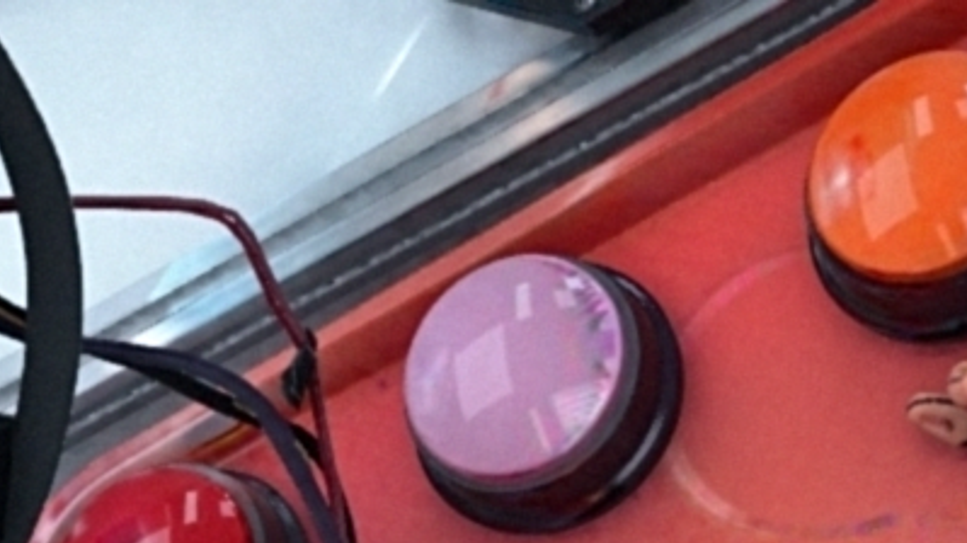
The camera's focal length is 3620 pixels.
Q: Is the pink button at (590, 355) small enough across to fit a 5in opening? Reply YES or NO.
A: YES
